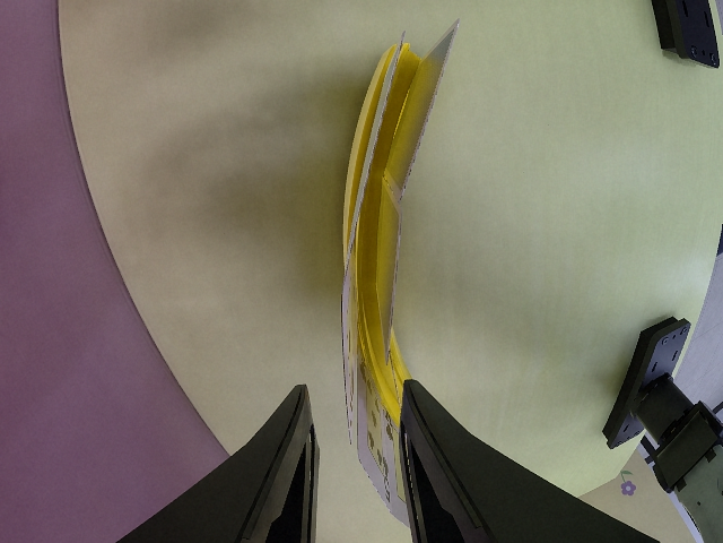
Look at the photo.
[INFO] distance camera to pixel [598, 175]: 19.4 cm
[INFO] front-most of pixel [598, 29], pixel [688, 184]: Pixel [598, 29]
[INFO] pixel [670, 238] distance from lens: 22.0 cm
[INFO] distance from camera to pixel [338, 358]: 24.2 cm
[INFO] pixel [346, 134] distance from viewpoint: 17.7 cm
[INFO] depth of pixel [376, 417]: 17.9 cm
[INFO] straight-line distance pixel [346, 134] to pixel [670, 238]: 31.4 cm
